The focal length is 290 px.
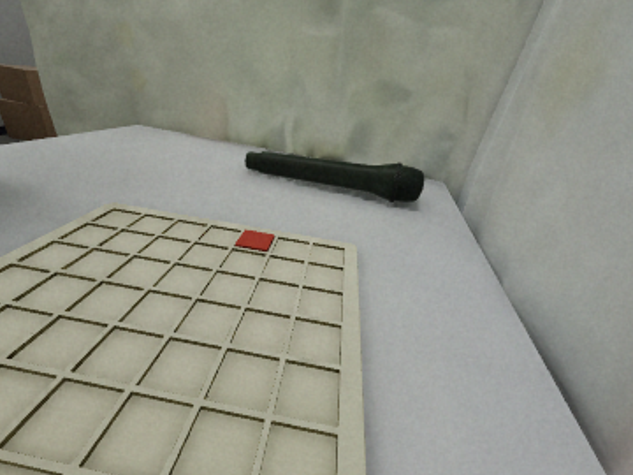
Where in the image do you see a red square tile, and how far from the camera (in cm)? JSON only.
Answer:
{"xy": [247, 240], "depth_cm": 22.7}

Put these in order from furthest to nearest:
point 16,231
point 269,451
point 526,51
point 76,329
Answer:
1. point 526,51
2. point 16,231
3. point 76,329
4. point 269,451

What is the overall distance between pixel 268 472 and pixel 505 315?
185 mm

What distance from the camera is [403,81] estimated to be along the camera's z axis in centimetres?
44.4

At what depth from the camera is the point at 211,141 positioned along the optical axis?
53.6 cm

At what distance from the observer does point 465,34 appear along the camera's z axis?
0.40 meters

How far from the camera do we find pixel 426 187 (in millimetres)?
461

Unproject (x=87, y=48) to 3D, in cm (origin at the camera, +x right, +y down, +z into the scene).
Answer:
(-44.0, -36.0, 54.2)

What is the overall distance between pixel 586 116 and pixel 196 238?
28.4 cm

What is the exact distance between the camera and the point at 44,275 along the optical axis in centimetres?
16.7

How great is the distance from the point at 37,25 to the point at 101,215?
638 millimetres

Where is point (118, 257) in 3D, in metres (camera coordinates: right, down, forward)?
(-0.136, 0.014, 0.191)

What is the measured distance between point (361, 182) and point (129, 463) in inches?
13.03

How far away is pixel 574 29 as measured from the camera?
223mm

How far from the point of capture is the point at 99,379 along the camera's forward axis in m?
0.12

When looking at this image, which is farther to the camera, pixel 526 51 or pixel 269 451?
pixel 526 51

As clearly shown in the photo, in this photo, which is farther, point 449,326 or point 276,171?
point 276,171

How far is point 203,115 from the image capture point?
1.788 feet
